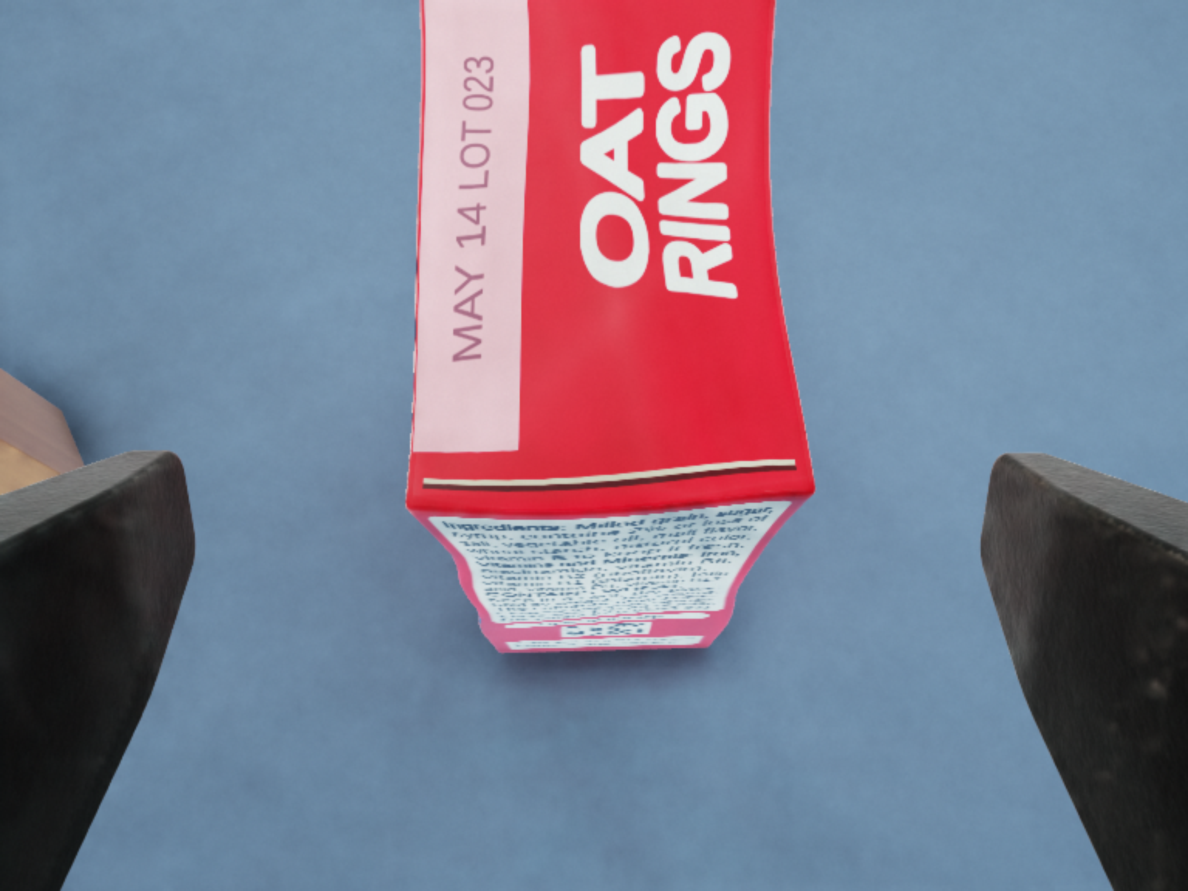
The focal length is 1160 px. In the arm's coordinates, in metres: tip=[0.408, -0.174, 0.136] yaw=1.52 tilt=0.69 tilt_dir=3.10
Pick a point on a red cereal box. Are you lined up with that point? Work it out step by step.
Red cereal box: pixel (670, 472)
Going straight down, the gripper lands at: (593, 665)
Gap right in the picture ≈ 0.007 m
Gap up in the picture ≈ 0.005 m
Picture right, in the arm's axes = (cos(yaw), sin(yaw)) = (cos(1.52), sin(1.52)) = (0.051, 0.999)
Picture up, in the arm's axes = (-sin(yaw), cos(yaw)) = (-0.999, 0.051)
Move = gap right × picture right + gap up × picture up = 0.007 × (0.051, 0.999) + 0.005 × (-0.999, 0.051) = (-0.005, 0.007) m
Target = tip + move = (0.408, -0.174) + (-0.005, 0.007) = (0.403, -0.167) m
Distance to move = √((-0.005)² + 0.007²) = 0.009 m
Lined up (within 0.02 m)? 0.009 < 0.02, so yes
